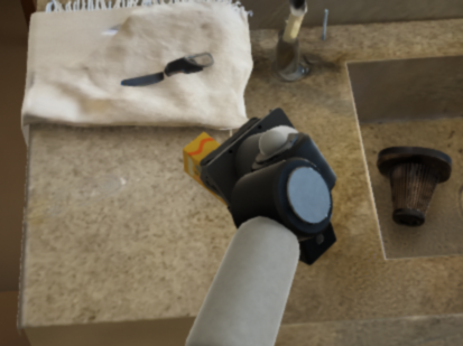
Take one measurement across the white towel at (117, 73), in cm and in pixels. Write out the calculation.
True size ≈ 26.5 cm
Edge pixels: (26, 73), (250, 73)
Size in pixels = 250 − 26 = 224 px
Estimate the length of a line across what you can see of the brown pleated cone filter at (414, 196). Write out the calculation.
True size ≈ 11.4 cm
Edge pixels: (414, 146), (414, 227)
Size in pixels = 227 − 146 = 81 px
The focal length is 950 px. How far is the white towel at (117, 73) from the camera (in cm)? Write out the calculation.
Depth = focal length × true size ÷ size in pixels = 950 × 26.5 ÷ 224 = 112.4 cm
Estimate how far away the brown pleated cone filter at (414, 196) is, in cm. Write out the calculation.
Depth = focal length × true size ÷ size in pixels = 950 × 11.4 ÷ 81 = 133.7 cm
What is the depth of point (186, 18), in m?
1.164
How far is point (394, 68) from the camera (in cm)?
135.2
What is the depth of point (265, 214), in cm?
72.6
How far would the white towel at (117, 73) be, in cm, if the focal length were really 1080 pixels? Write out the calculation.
Depth = focal length × true size ÷ size in pixels = 1080 × 26.5 ÷ 224 = 127.8 cm
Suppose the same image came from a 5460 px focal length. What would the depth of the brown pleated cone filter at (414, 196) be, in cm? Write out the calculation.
Depth = focal length × true size ÷ size in pixels = 5460 × 11.4 ÷ 81 = 768.4 cm
